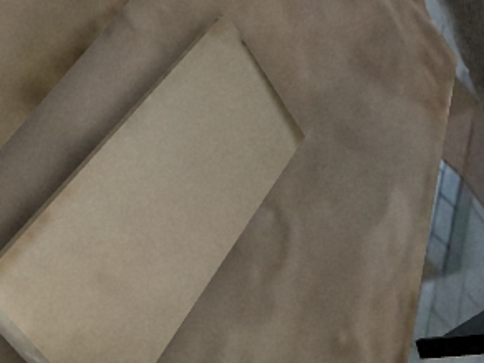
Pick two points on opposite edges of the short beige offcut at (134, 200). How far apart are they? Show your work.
Actual size ≈ 7.6 cm
Edges: (88, 157), (213, 273)
Apparent size = √((213 − 88)² + (273 − 157)²) = 171 px
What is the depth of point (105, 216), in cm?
31.0
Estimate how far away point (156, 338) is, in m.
0.311
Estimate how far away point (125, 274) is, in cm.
30.9
